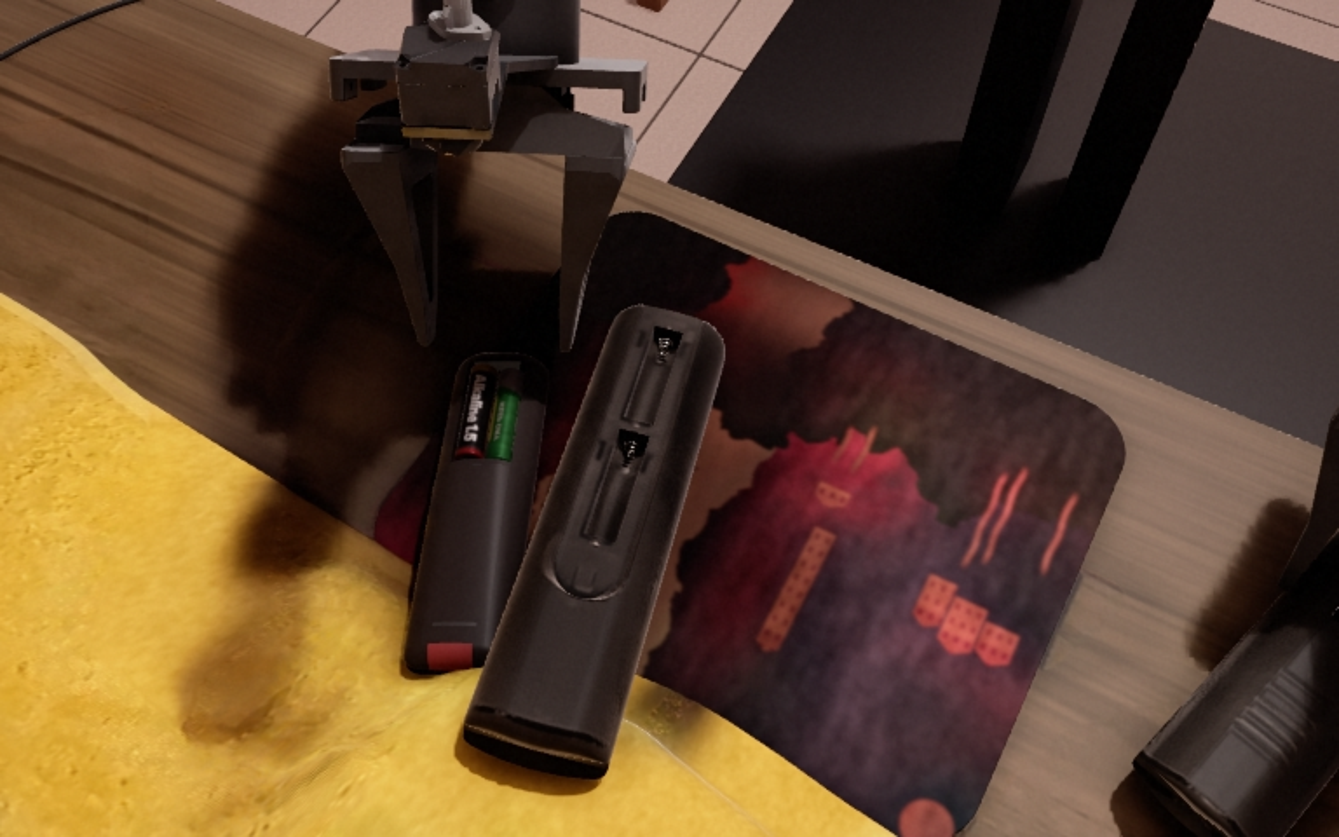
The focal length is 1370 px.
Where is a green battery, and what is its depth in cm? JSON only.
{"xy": [502, 443], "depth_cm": 48.6}
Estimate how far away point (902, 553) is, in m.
0.49
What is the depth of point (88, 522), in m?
0.47
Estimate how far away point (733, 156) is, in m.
1.25
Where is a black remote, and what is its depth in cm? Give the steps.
Position in the image: (593, 590)
Edge pixels: (537, 521), (667, 558)
Apparent size = sqrt((667 - 537)^2 + (558 - 521)^2) = 135 px
True size: about 4.5 cm
Depth = focal length * true size / apparent size = 1370 * 4.5 / 135 = 45.7 cm
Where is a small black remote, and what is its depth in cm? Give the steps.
Position in the image: (473, 581)
Edge pixels: (428, 506), (529, 524)
Apparent size = sqrt((529 - 428)^2 + (524 - 506)^2) = 103 px
True size: about 3.6 cm
Depth = focal length * true size / apparent size = 1370 * 3.6 / 103 = 47.9 cm
